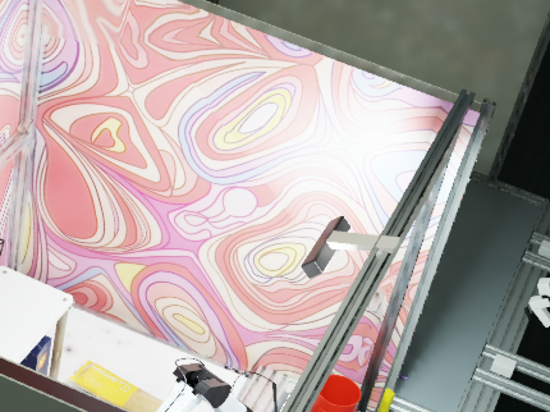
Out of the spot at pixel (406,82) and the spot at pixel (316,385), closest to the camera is the spot at pixel (316,385).
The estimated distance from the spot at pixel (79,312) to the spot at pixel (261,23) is 3.2 ft.
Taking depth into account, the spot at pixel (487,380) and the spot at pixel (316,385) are 5.4 ft apart.
